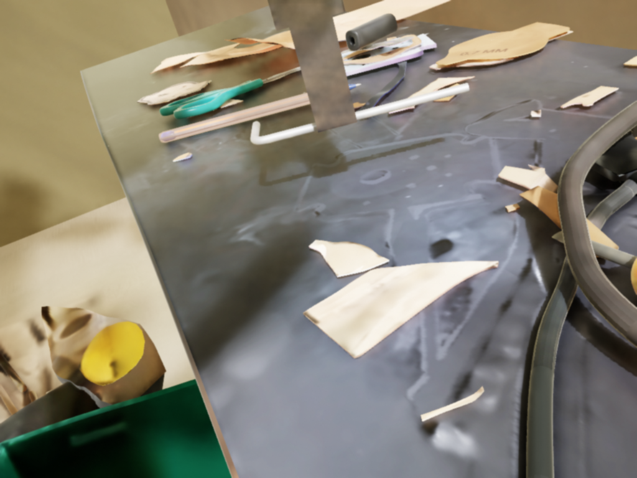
How far into the scene is the pointed cardboard scrap near x=336, y=254, counting from the camera?
~0.253 meters
Distance of the thin dark cable near x=540, y=440 from camera < 0.08 meters?
no
i need the depth for the beige cardboard offcut near x=387, y=297
~0.220 meters
